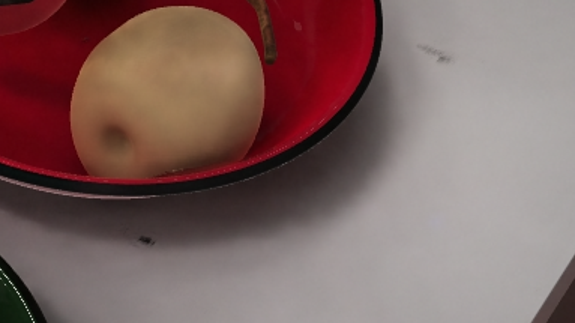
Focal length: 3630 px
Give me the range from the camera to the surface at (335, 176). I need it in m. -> about 1.51 m
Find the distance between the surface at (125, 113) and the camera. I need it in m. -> about 1.44 m
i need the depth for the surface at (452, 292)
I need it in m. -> about 1.47 m
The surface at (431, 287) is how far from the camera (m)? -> about 1.47 m
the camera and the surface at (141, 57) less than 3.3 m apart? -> yes
